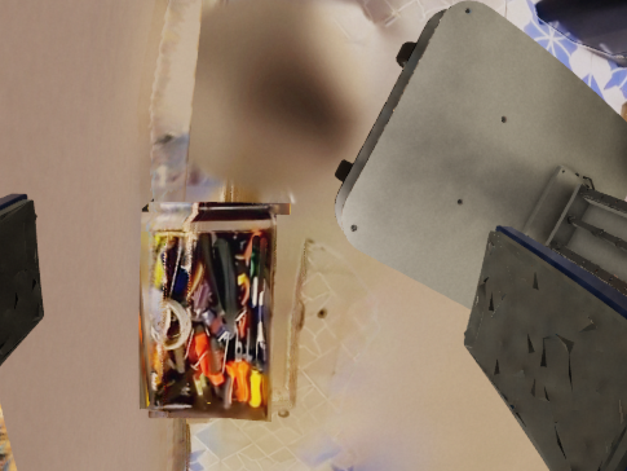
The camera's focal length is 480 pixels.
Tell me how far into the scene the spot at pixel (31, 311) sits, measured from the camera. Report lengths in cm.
7.9 cm.
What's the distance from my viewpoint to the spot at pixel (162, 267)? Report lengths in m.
0.748 m.
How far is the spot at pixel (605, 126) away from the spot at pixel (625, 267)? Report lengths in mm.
330 mm.
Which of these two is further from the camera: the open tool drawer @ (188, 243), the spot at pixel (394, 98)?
The spot at pixel (394, 98).
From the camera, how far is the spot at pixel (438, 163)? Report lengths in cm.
83.3 cm.
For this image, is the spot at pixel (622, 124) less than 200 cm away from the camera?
Yes.
